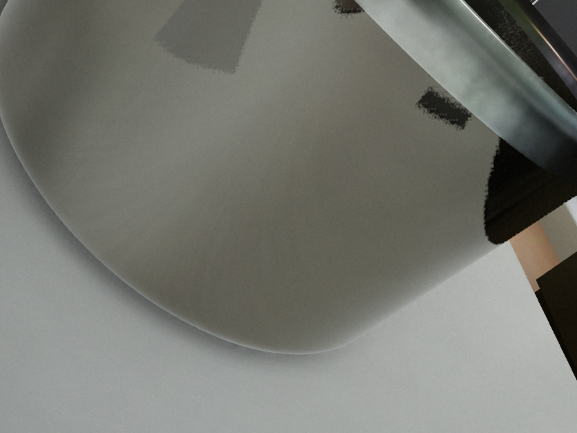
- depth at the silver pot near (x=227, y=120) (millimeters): 140
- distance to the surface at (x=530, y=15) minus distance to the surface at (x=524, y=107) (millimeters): 122
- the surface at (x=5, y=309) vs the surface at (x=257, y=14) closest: surface at (x=257, y=14)
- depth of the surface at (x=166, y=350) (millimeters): 174
